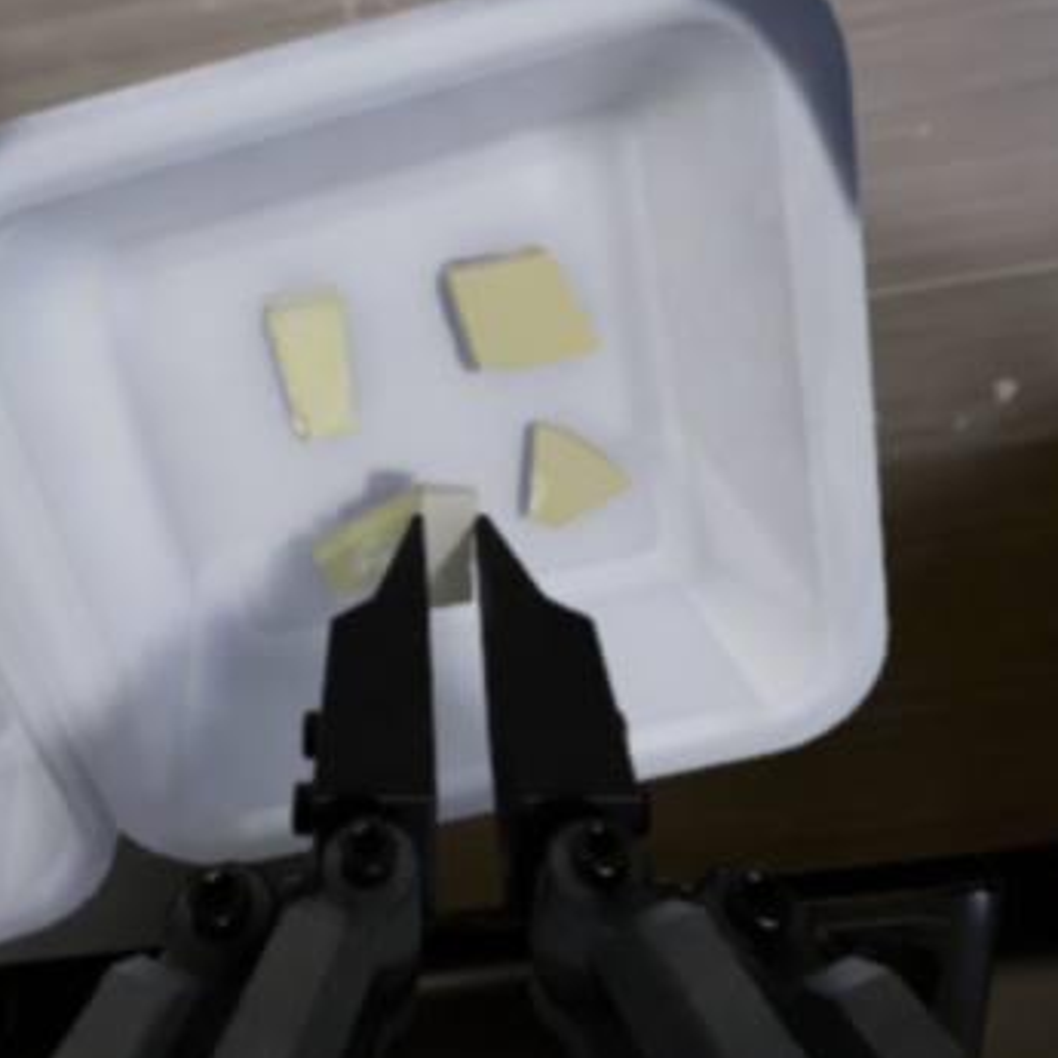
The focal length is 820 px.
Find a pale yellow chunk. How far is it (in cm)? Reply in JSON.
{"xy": [565, 486], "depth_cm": 18.4}
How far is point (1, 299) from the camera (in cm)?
13.6
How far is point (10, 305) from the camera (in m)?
0.14
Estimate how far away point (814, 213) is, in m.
0.14
